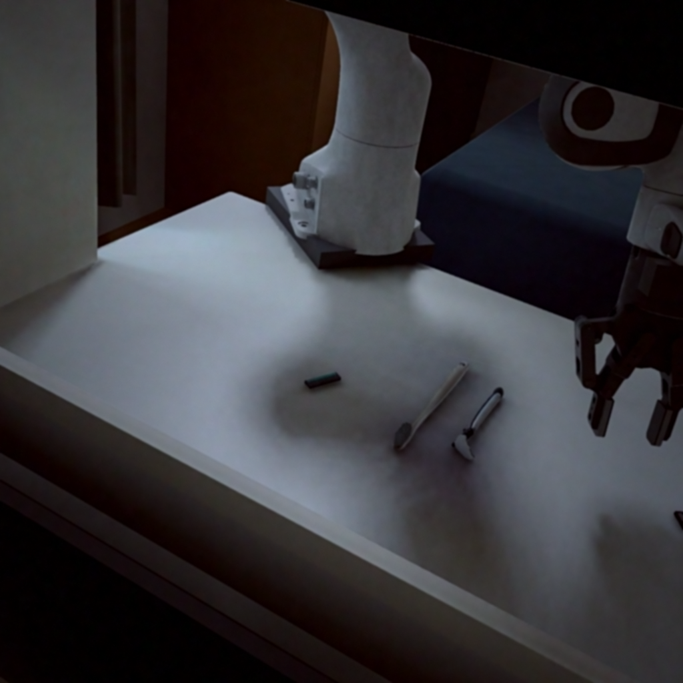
**Question:** Is point (625, 624) more distant from the camera than 100 cm? Yes or no?
**Answer:** no

**Question:** Is the razor handle located at (481, 416) set back farther from the camera than point (292, 31)? Yes or no?
**Answer:** no

**Question:** Compute the depth of the toothbrush located at (406, 431) in camera coordinates. [centimeters] Just the number.
**Answer:** 68.5

**Question:** point (203, 456) vs point (575, 377), which is further away
**Answer:** point (575, 377)

**Question:** Pick the nearer of point (269, 528) and point (320, 356).
**Answer:** point (269, 528)

**Question:** how far the toothbrush located at (406, 431) from the razor handle located at (481, 416)
[centimeters] Just the number.
**Answer:** 9.3

